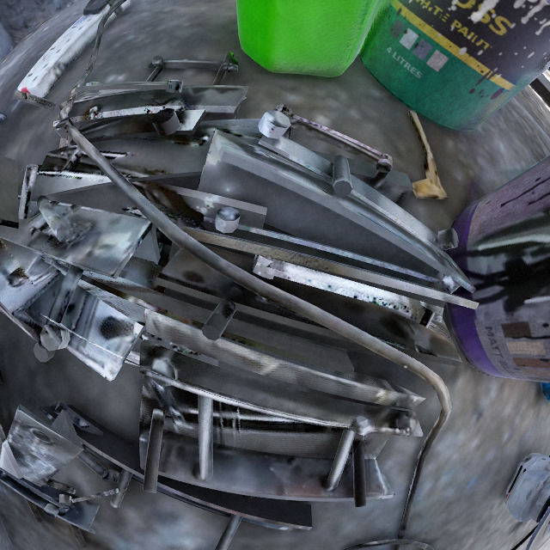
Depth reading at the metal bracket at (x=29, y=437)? That's 79 millimeters.
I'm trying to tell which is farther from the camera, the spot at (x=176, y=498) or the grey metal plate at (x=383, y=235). The spot at (x=176, y=498) is further away.
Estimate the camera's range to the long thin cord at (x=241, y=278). The camera is 109 millimeters from the long thin cord at (x=241, y=278).
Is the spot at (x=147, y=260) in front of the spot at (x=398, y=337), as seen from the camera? No.
